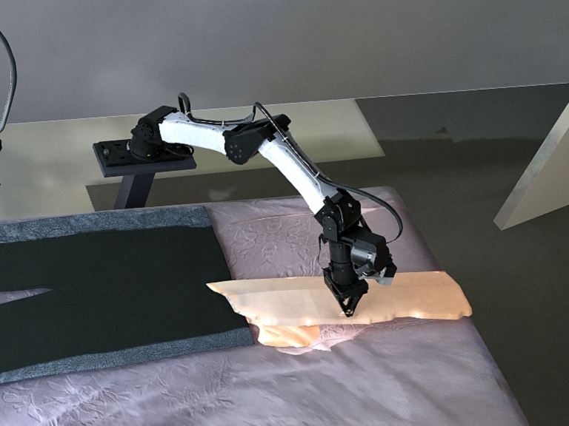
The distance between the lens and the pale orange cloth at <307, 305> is 9 ft.
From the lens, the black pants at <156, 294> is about 9 ft away.
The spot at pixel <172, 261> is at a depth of 9 ft.
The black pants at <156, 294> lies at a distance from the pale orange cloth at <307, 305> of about 1 ft.
